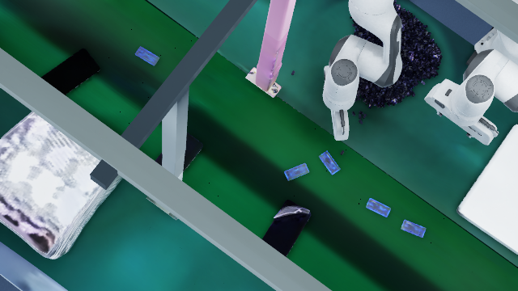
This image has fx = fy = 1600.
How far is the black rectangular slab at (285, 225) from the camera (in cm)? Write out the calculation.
Actual size ≈ 7.9 cm
Edges: (274, 219), (299, 234)
Apparent size = √((299 - 274)² + (234 - 219)²) = 29 px
Depth = focal length × actual size / apparent size = 1600 × 7.9 / 29 = 435.9 cm
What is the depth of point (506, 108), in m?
4.49
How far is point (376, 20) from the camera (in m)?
4.02
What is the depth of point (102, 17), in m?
4.49
